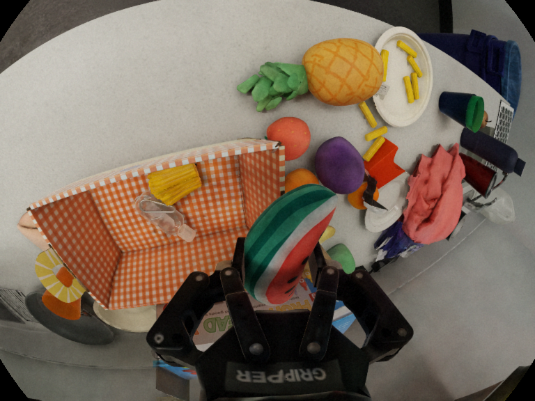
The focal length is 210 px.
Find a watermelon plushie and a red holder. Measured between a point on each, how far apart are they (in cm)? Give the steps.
Watermelon plushie: at (293, 217), depth ≈ 13.0 cm
Red holder: at (385, 165), depth ≈ 32.7 cm
Offset across the image ≈ 20.0 cm
Depth offset = 32.7 − 13.0 = 19.7 cm
Straight-line distance = √(offset across the image² + depth offset²) = √(20.0² + 19.7²) = 28.1 cm
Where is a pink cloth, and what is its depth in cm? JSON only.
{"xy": [426, 210], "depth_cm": 41.2}
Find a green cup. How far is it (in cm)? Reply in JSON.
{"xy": [477, 114], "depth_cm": 28.0}
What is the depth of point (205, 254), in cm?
28.9
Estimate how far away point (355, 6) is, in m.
0.85
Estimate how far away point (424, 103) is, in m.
0.30
